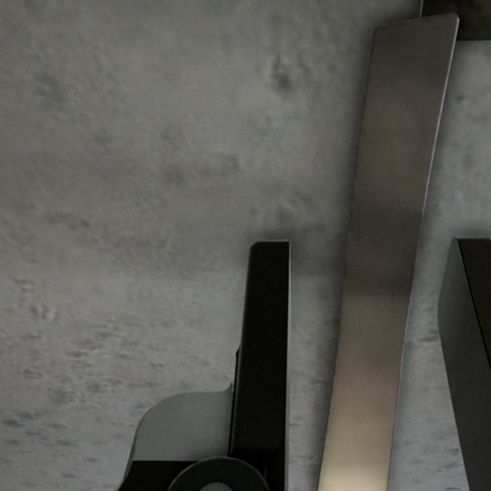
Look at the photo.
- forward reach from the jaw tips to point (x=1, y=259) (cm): 0.7
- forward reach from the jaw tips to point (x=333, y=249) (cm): 0.6
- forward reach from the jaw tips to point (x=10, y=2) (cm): 0.6
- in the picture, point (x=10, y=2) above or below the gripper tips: above
